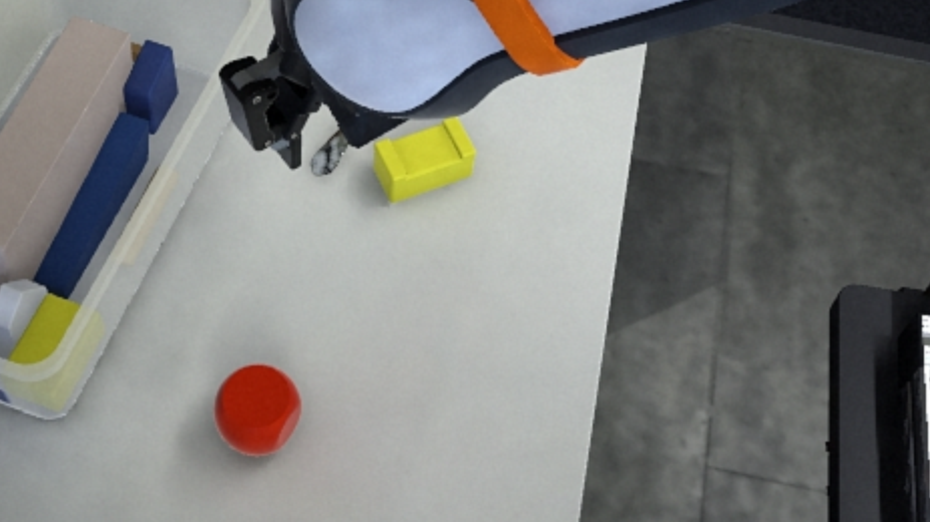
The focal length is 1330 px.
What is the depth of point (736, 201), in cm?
205.6
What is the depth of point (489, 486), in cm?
84.4
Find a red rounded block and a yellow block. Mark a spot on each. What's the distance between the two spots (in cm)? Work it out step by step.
Red rounded block: pixel (274, 410), depth ≈ 82.0 cm
Yellow block: pixel (408, 167), depth ≈ 94.1 cm
Gap in the image plane ≈ 17.0 cm
Depth gap = 94.1 - 82.0 = 12.1 cm
Straight-line distance = sqrt(gap in the image plane^2 + depth gap^2) = sqrt(17.0^2 + 12.1^2) = 20.9 cm
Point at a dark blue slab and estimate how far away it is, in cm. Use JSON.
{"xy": [83, 243], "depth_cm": 90.0}
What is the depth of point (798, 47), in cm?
223.2
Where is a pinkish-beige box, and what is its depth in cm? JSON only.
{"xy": [37, 197], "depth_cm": 86.0}
